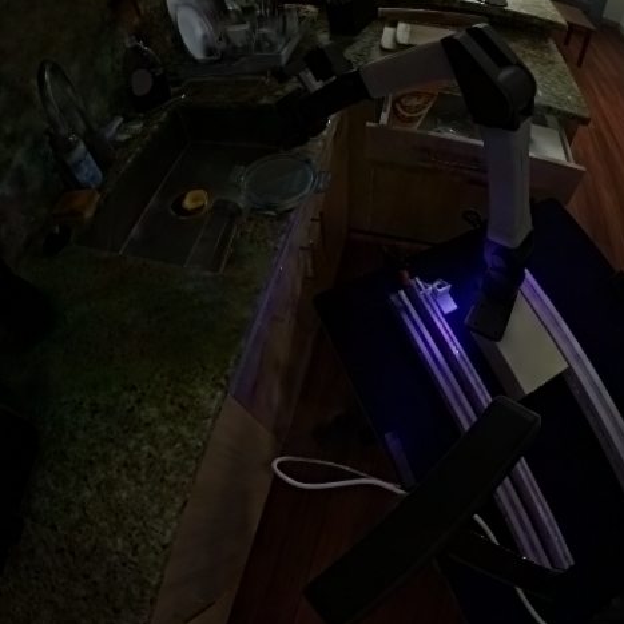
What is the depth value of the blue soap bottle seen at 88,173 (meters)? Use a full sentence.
From the viewpoint of this photo, the blue soap bottle seen at 88,173 is 0.795 m away.
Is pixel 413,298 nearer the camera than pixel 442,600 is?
yes
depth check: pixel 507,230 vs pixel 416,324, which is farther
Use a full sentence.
Of the two, pixel 507,230 and pixel 416,324, the farther is pixel 416,324.
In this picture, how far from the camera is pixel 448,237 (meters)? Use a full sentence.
Seen from the camera, pixel 448,237 lies at a depth of 1.565 m.
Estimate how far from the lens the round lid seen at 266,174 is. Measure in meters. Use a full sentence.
The depth at the round lid seen at 266,174 is 0.795 m.
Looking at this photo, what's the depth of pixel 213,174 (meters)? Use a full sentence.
From where the picture was taken, pixel 213,174 is about 1.030 m away.
